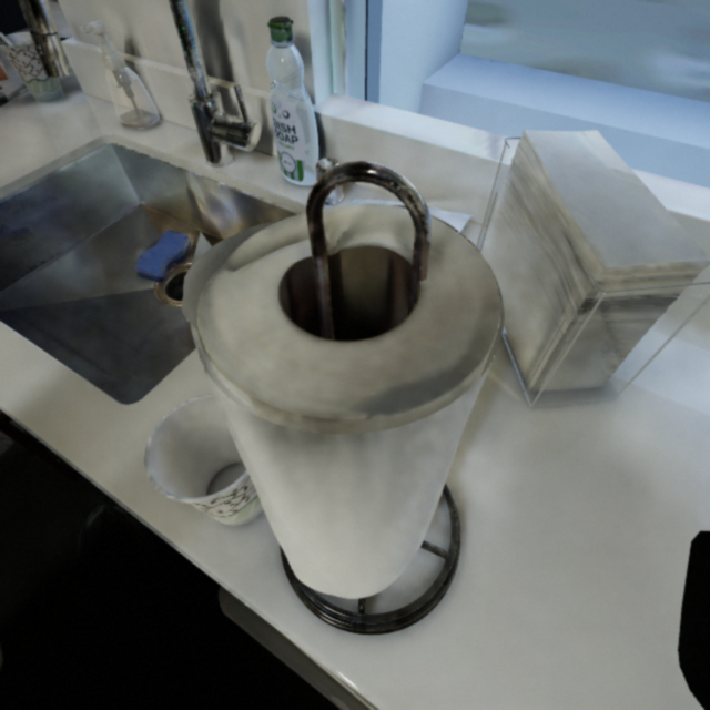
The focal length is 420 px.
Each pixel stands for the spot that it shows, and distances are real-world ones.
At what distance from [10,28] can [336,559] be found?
1765 millimetres

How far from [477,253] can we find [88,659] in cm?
137.9

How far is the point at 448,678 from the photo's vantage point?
0.326m

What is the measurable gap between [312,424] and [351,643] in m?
0.317

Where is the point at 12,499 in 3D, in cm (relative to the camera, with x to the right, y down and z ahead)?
(-103.4, 43.7, 127.8)

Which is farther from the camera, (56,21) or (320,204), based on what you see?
(56,21)

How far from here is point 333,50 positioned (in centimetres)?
67.6

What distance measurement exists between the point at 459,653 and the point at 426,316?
1.088 ft

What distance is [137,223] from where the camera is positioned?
0.954m

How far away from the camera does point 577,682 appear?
0.324 meters

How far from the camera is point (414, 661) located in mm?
332

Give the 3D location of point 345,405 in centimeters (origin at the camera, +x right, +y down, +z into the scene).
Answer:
(-0.2, 1.3, 10.6)

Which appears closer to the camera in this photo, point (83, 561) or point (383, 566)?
point (383, 566)

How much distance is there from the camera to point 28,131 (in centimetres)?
87.0

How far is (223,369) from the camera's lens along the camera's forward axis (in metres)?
0.112

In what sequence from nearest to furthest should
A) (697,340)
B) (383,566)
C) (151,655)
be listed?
(383,566) < (697,340) < (151,655)

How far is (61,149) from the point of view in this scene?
2.706 feet
